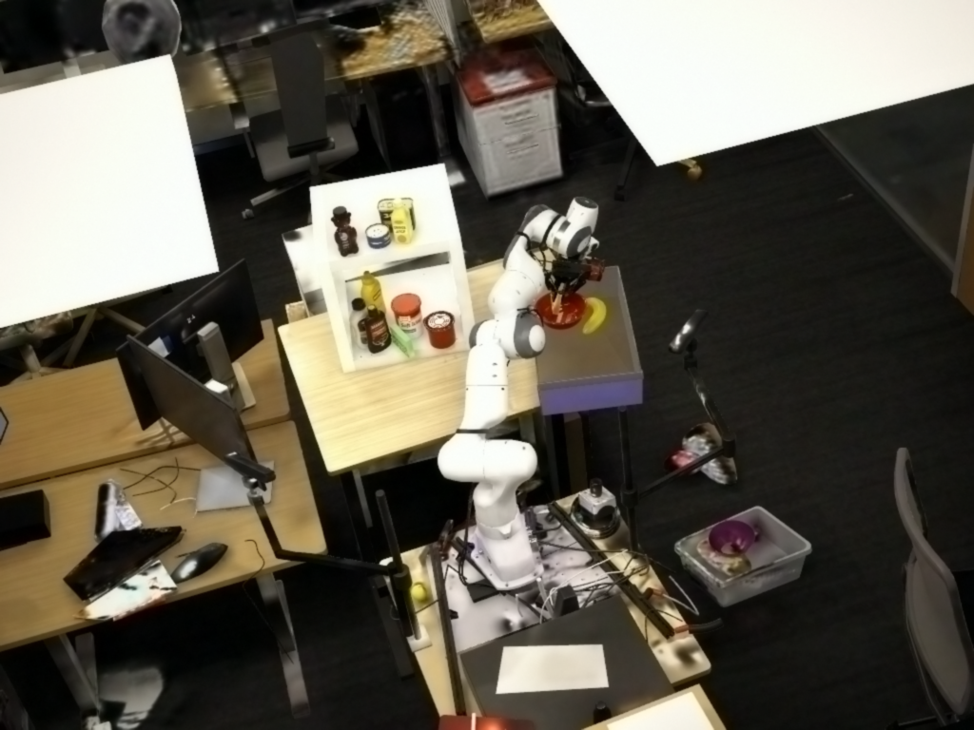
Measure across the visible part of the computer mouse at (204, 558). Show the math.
Actual span: about 17.7 cm
Edge pixels: (173, 579), (225, 544)
Apparent span = sqrt((225 - 173)^2 + (579 - 544)^2) = 63 px
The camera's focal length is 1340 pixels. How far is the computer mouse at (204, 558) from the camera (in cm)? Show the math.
Distance = focal length * actual span / apparent span = 1340 * 17.7 / 63 = 376.5 cm
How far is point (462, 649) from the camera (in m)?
3.460
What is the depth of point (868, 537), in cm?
459.9
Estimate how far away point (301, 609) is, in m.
4.651
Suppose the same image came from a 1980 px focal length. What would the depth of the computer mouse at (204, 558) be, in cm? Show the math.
Distance = focal length * actual span / apparent span = 1980 * 17.7 / 63 = 556.3 cm
